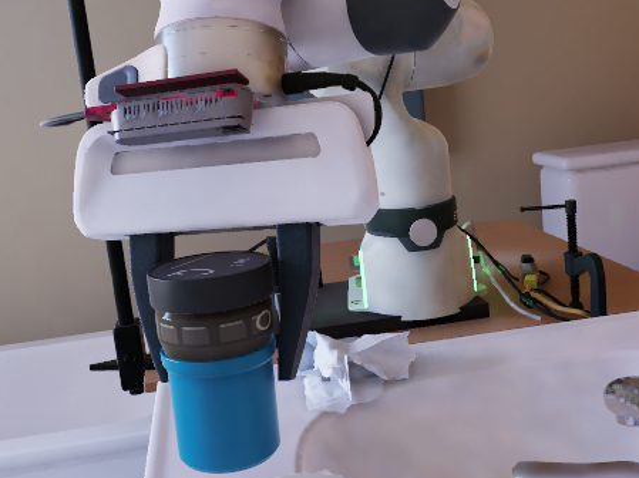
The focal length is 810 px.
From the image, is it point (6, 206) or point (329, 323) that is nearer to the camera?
point (329, 323)

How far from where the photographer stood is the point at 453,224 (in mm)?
1029

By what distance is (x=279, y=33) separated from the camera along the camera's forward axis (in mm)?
518

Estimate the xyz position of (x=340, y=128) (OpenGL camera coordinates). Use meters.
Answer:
(0.013, 0.067, -0.491)

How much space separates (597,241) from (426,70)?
1412 mm

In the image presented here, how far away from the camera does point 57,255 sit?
2240 mm

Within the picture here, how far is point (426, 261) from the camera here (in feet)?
3.329

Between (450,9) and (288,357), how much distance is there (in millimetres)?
259

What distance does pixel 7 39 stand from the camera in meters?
2.113

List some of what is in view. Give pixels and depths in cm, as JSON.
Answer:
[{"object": "blue container", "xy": [239, 377], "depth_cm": 47.9}, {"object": "white tissue", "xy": [330, 364], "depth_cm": 71.0}]

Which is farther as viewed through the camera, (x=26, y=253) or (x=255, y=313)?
(x=26, y=253)

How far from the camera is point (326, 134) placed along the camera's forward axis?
0.494 m

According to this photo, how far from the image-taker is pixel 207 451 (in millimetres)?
486

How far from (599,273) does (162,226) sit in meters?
0.614

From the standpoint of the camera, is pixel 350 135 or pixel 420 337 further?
pixel 420 337

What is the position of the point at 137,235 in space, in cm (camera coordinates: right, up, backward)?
(-11.9, 0.2, -52.7)

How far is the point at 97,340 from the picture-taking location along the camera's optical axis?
87.66 inches

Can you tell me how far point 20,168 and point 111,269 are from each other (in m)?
1.362
